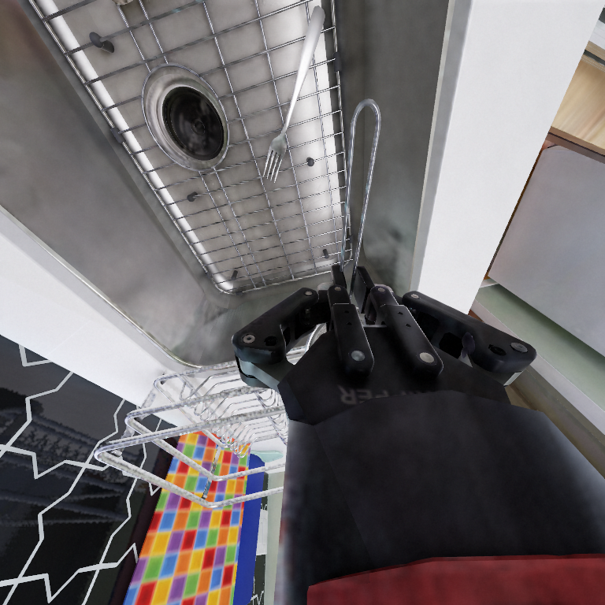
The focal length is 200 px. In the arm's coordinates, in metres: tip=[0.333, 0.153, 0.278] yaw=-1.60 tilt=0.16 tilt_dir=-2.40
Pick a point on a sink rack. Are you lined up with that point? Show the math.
Sink rack: at (336, 60)
Where the gripper would land: (307, 190)
Offset right in the picture ~ 0.034 m
Offset up in the picture ~ 0.167 m
Picture right, in the arm's axes = (cos(yaw), sin(yaw)) = (cos(-1.60), sin(-1.60)) = (-0.029, -1.000)
Picture up, in the arm's axes = (-sin(yaw), cos(yaw)) = (1.000, -0.029)
Move = offset right * picture right + offset up * picture up = 0.034 * (-0.029, -1.000) + 0.167 * (1.000, -0.029) = (0.166, -0.039) m
Goal = tip + move = (0.333, 0.153) + (0.166, -0.039) = (0.499, 0.114) m
Length of the move = sqrt(0.166**2 + (-0.039)**2) = 0.171 m
Lined up (within 0.02 m)? 0.171 >= 0.02, so no
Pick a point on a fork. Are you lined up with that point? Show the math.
Fork: at (317, 24)
Where the gripper would land: (307, 190)
Offset right in the picture ~ 0.004 m
Offset up in the picture ~ 0.195 m
Picture right, in the arm's axes = (cos(yaw), sin(yaw)) = (cos(-1.60), sin(-1.60)) = (-0.029, -1.000)
Picture up, in the arm's axes = (-sin(yaw), cos(yaw)) = (1.000, -0.029)
Move = offset right * picture right + offset up * picture up = 0.004 * (-0.029, -1.000) + 0.195 * (1.000, -0.029) = (0.195, -0.010) m
Goal = tip + move = (0.333, 0.153) + (0.195, -0.010) = (0.528, 0.143) m
Length of the move = sqrt(0.195**2 + (-0.010)**2) = 0.195 m
Lined up (within 0.02 m)? 0.195 >= 0.02, so no
